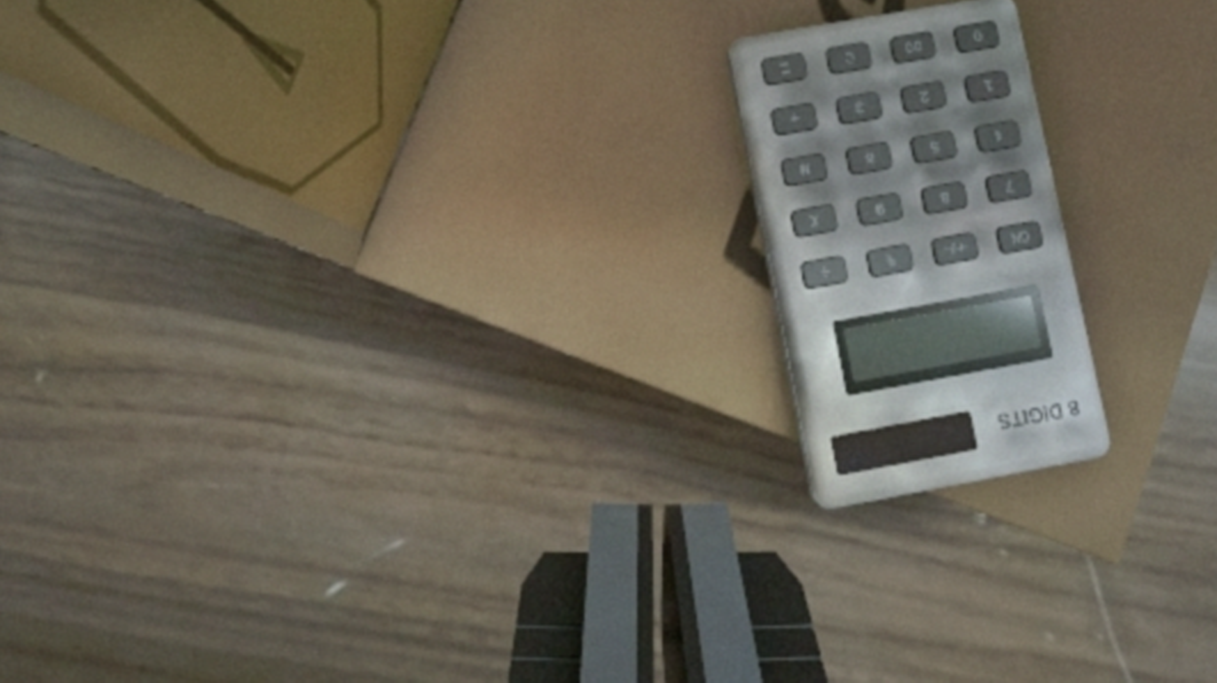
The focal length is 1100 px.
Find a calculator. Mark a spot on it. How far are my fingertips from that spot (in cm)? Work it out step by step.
Where the fingertips would meet: at (659, 609), depth: about 12.1 cm
Calculator: at (945, 299), depth: about 19.8 cm
Forward = object depth - fingertip depth = 19.8 - 12.1 = 7.7 cm
Right of the fingertips: about 5.5 cm
Down from the fingertips: about -2.9 cm
Straight-line distance = sqrt(forward^2 + right^2 + down^2) = sqrt(7.7^2 + 5.5^2 + (-2.9)^2) = 9.9 cm
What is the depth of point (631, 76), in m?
0.205
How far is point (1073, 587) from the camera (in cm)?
28.4
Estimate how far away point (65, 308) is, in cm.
28.5
